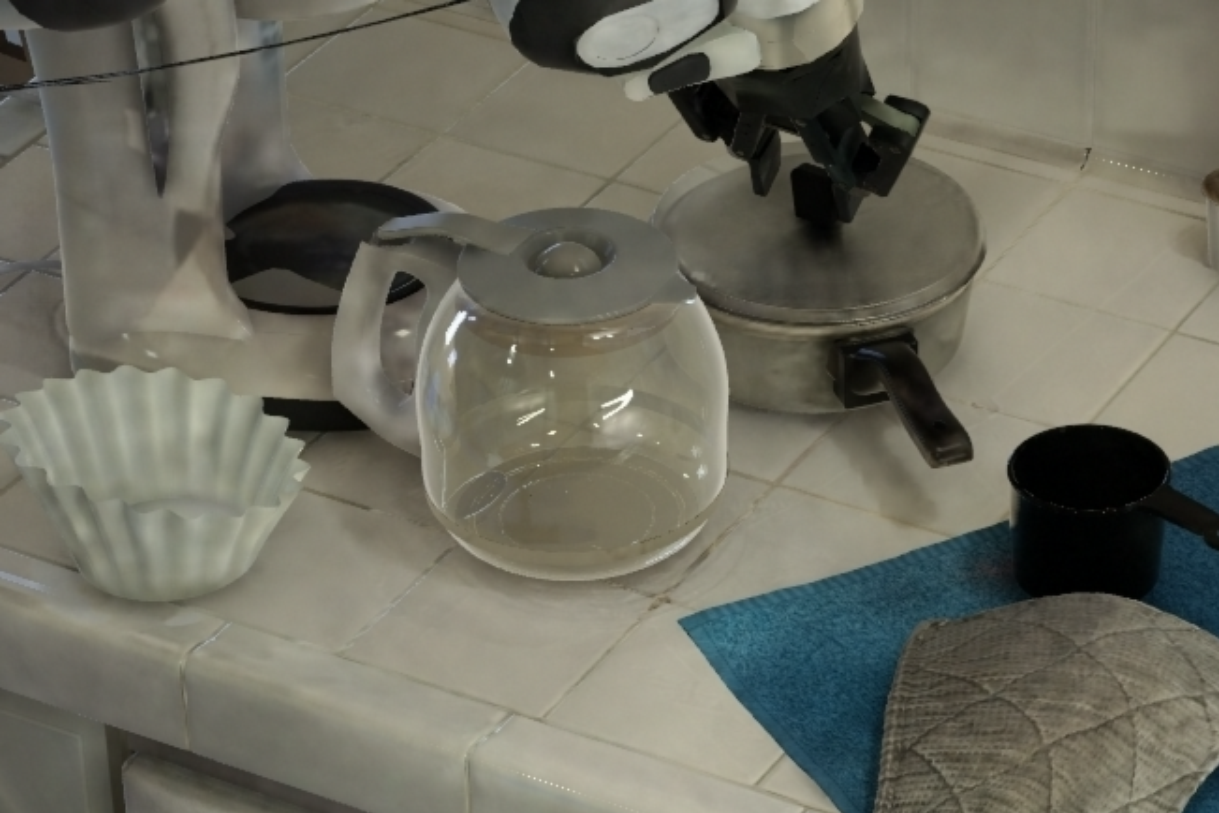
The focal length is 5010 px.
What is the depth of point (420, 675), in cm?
234.5
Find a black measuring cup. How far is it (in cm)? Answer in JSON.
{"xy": [1088, 502], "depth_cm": 241.6}
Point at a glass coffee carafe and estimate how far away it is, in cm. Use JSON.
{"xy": [600, 411], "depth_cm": 233.7}
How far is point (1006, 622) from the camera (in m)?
2.316
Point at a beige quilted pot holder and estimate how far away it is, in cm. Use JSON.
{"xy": [1101, 746], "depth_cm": 222.0}
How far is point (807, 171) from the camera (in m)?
2.530
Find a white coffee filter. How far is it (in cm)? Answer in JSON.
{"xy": [141, 516], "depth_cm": 233.9}
